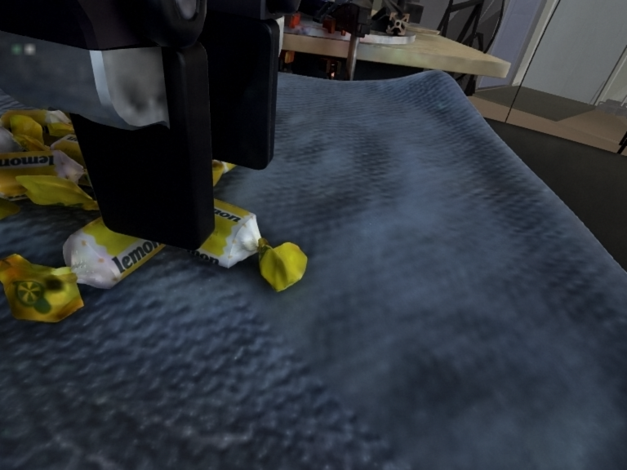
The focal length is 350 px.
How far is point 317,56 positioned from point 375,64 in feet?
0.303

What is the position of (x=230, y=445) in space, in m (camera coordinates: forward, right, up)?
(0.061, -0.015, -0.037)

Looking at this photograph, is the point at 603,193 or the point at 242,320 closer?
the point at 242,320

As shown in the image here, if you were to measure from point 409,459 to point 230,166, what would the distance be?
0.363 ft

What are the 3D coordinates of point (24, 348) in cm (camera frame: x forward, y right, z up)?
(7.3, -6.1, -2.4)

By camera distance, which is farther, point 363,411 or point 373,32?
point 373,32

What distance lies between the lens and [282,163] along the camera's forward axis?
160 millimetres

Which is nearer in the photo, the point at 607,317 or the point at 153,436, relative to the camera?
the point at 153,436

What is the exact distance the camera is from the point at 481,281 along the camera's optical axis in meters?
0.111

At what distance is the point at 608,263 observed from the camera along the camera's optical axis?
0.387 feet

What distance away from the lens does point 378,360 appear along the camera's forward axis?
8.2 cm

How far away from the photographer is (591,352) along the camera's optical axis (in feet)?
0.299

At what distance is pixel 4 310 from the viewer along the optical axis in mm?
81

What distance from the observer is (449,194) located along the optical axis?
0.155 meters

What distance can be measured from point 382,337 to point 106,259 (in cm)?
6.8

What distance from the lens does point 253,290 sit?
0.303 feet

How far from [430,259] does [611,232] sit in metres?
0.107
